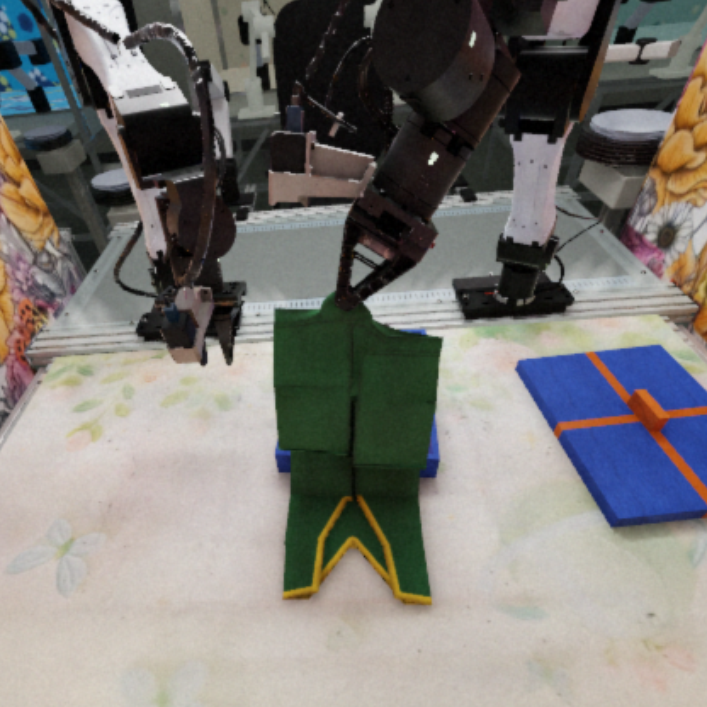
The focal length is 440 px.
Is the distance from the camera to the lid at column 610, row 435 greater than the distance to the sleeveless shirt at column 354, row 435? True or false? True
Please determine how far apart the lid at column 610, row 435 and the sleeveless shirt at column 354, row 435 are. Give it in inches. 14.5 inches
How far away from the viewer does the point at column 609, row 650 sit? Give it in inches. 15.5 inches
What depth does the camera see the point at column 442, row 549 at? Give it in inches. 18.9 inches
